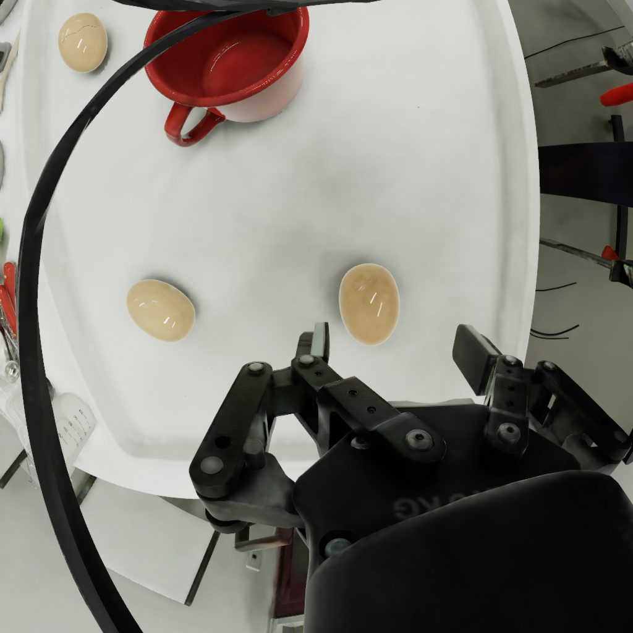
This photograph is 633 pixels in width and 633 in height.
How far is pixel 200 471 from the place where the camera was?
0.066 m

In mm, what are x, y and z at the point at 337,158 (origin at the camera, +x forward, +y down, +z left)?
(210, -115, -16)

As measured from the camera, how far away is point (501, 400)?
0.275 ft

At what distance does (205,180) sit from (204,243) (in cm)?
5.0

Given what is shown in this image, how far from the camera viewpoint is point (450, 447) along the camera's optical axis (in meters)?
0.076

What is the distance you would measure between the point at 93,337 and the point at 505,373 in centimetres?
35.2

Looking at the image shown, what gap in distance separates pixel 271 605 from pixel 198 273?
127.9cm

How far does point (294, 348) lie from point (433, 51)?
0.905 ft

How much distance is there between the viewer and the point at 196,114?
19.6cm

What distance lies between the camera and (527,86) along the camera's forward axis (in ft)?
0.503

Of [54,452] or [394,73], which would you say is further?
[394,73]

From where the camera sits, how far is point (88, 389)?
269mm

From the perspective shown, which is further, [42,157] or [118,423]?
[118,423]

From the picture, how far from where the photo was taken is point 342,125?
200 millimetres

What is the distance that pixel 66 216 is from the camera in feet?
0.734

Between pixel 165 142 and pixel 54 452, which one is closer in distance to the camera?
pixel 54 452

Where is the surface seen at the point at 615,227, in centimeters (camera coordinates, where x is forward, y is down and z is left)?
(86.7, -37.9, -126.8)
